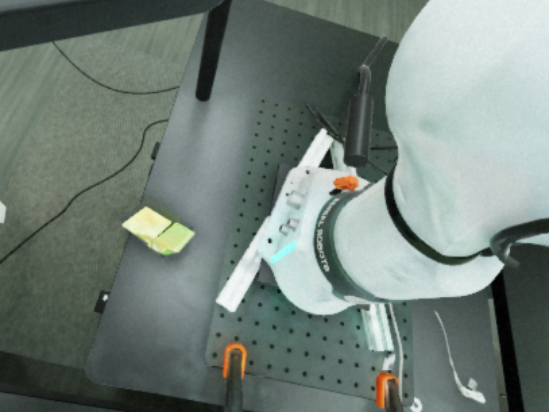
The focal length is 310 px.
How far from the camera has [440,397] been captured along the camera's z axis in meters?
0.506

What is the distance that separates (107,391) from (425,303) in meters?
0.984

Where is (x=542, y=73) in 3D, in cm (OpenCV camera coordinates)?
(8.6, -4.4, 12.1)

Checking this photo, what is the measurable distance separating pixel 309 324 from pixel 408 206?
299mm

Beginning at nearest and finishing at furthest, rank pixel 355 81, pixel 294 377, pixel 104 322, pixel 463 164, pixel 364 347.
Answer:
pixel 463 164
pixel 104 322
pixel 294 377
pixel 364 347
pixel 355 81

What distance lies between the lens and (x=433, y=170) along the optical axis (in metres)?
0.170

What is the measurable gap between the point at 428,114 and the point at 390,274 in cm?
16.4

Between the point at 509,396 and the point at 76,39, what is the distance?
184.8cm

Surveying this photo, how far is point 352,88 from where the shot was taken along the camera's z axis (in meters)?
0.664

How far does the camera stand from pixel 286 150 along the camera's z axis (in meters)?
0.547

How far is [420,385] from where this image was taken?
1.643 ft

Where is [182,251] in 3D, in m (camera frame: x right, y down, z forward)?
(-0.142, 0.068, 0.437)

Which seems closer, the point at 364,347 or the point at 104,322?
the point at 104,322

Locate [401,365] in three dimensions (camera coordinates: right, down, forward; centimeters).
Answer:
(16.6, 22.2, 46.9)

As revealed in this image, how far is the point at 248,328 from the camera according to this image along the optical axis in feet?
1.397

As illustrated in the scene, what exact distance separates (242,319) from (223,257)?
92mm

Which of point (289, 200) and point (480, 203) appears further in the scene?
point (289, 200)

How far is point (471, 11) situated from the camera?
0.129 metres

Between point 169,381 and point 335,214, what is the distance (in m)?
0.298

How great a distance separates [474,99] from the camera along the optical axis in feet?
0.428

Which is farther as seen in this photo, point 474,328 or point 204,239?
point 474,328

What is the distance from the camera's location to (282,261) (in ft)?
1.331

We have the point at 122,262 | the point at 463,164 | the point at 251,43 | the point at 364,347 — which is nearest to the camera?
the point at 463,164
